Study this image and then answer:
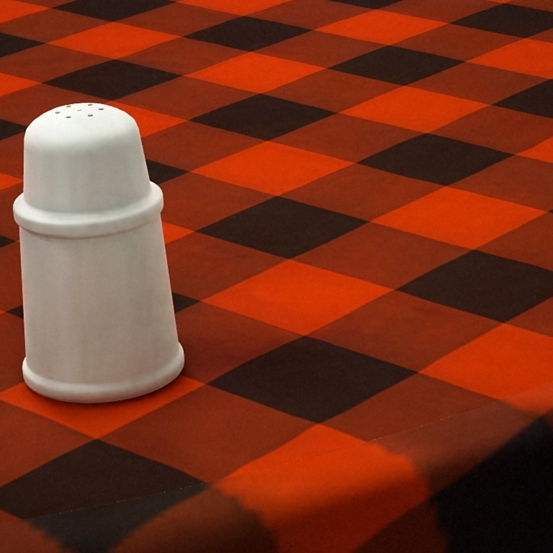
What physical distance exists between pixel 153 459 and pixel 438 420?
73 mm

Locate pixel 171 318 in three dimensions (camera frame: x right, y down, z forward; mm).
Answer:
(-28, 11, 570)

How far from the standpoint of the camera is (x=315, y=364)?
578 millimetres

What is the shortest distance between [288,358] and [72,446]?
0.074m

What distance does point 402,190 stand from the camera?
70.7 cm

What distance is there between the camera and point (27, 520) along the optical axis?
501 mm

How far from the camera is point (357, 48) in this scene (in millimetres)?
868

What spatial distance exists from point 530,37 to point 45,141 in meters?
0.376

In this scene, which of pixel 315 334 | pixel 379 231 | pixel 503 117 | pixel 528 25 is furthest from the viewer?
pixel 528 25

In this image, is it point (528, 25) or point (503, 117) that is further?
point (528, 25)

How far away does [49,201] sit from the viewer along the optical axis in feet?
1.789

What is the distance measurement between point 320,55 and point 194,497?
0.383 metres

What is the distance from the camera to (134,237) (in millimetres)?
551

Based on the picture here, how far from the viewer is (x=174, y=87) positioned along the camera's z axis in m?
0.826

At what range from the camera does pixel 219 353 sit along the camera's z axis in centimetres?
58.7

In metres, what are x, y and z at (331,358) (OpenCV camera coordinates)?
(0.015, 0.022, 0.582)

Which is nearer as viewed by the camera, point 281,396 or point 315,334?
point 281,396
